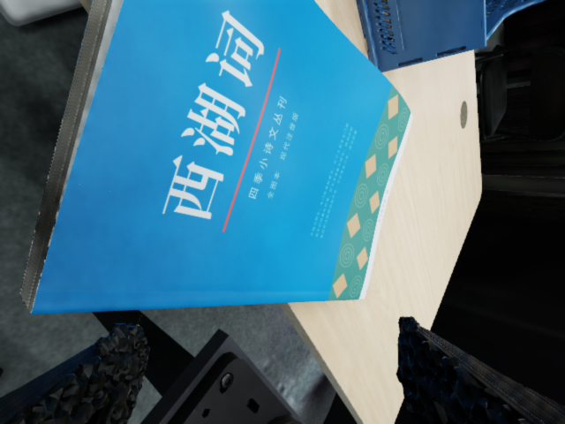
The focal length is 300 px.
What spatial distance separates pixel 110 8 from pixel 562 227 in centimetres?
187.4

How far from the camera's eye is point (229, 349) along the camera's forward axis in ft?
0.65

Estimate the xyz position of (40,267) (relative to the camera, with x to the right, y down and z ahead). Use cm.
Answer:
(-8.3, 1.9, 10.2)

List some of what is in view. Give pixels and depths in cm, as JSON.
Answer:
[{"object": "book", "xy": [251, 140], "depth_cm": 14.3}]

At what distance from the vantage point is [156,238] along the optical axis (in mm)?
123

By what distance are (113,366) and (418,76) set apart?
0.43m

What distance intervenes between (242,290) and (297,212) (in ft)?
0.18

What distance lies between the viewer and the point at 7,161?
1.762 feet

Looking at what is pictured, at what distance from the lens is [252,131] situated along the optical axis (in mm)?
142

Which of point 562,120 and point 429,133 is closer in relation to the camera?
point 429,133

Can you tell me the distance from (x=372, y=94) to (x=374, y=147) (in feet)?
0.13

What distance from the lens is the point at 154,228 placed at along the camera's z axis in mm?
122

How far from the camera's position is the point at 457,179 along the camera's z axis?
556 millimetres

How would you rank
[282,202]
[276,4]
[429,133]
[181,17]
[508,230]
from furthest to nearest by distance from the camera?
[508,230]
[429,133]
[282,202]
[276,4]
[181,17]

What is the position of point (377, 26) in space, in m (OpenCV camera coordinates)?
(0.086, -0.169, 0.271)

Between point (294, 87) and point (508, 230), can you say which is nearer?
point (294, 87)

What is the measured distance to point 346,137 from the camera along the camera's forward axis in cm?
20.1

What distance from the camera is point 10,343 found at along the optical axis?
1.850ft
